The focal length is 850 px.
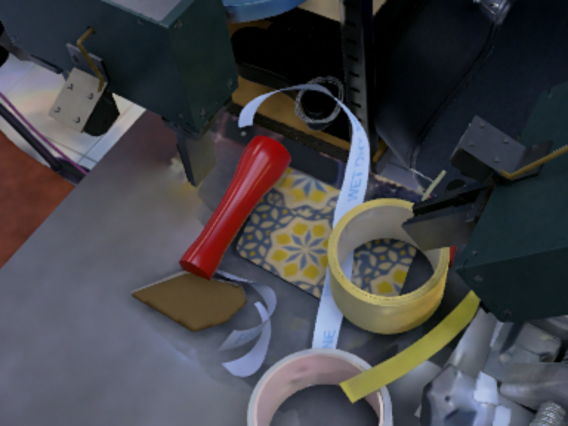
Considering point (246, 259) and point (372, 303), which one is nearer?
point (372, 303)

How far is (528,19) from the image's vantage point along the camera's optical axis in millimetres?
1324

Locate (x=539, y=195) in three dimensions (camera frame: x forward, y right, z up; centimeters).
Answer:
(42.9, 13.1, 0.9)

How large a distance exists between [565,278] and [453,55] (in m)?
1.052

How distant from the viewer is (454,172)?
1.546m

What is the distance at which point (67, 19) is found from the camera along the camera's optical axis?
481 mm

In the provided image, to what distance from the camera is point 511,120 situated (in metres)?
1.512

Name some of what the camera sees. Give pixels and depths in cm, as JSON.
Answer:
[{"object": "white tape roll", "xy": [281, 372], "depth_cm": 57.2}, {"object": "red tool handle", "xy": [264, 164], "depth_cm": 68.6}, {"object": "yellow masking tape roll", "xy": [361, 309], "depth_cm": 60.0}]

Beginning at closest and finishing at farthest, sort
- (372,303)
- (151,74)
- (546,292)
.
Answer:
(546,292) < (151,74) < (372,303)

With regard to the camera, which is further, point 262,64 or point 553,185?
point 262,64

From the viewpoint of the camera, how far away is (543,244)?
0.395 meters

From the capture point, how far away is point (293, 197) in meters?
0.704

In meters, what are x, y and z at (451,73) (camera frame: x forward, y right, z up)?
(1.394, 0.278, 0.232)

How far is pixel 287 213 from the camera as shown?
69.6 centimetres

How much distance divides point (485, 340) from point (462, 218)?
0.110 metres

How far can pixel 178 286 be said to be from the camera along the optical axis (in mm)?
661

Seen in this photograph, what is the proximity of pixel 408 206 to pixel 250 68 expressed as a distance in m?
1.120

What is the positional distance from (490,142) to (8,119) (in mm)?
1484
